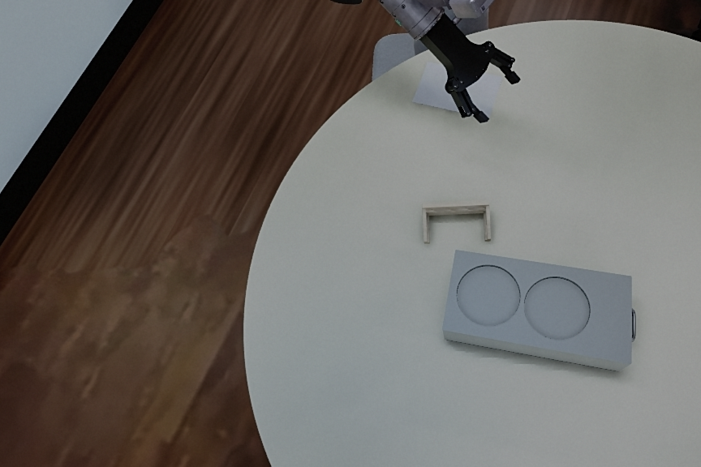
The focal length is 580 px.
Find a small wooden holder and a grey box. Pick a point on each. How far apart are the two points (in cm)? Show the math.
Small wooden holder: pixel (485, 210), depth ≈ 89.6 cm
Grey box: pixel (578, 300), depth ≈ 79.2 cm
Difference in the image plane ≈ 17.1 cm
Depth difference = 89.6 - 79.2 = 10.4 cm
Straight-line distance = sqrt(difference in the image plane^2 + depth difference^2) = sqrt(17.1^2 + 10.4^2) = 20.0 cm
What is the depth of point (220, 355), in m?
1.670
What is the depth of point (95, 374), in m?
1.692
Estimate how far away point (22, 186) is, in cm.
190.4
